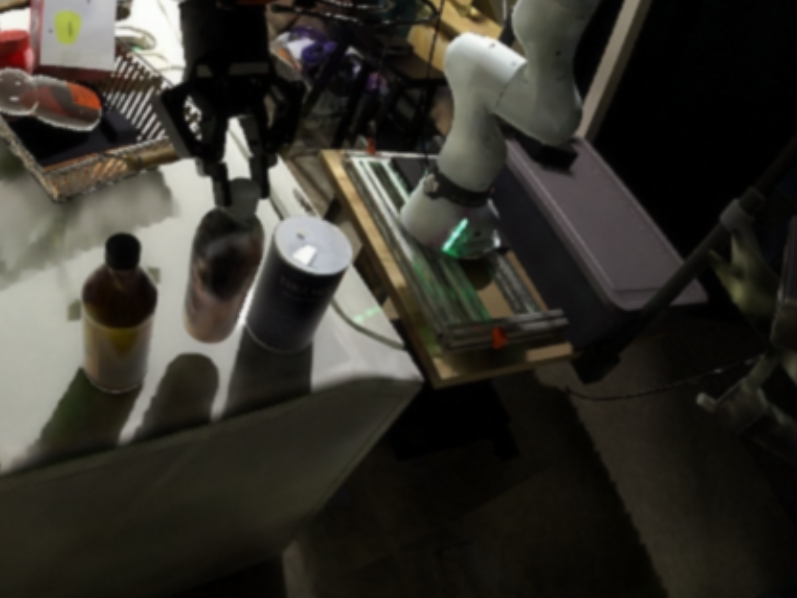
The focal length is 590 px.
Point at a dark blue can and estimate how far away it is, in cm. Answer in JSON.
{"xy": [307, 284], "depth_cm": 58.8}
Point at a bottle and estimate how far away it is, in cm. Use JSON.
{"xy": [119, 355], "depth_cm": 51.9}
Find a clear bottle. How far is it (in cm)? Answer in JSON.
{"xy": [73, 102], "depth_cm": 71.8}
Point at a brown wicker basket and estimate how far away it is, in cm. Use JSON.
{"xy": [140, 161], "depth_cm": 60.1}
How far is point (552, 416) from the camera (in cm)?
203.0
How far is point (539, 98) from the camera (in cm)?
84.1
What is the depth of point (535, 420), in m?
1.99
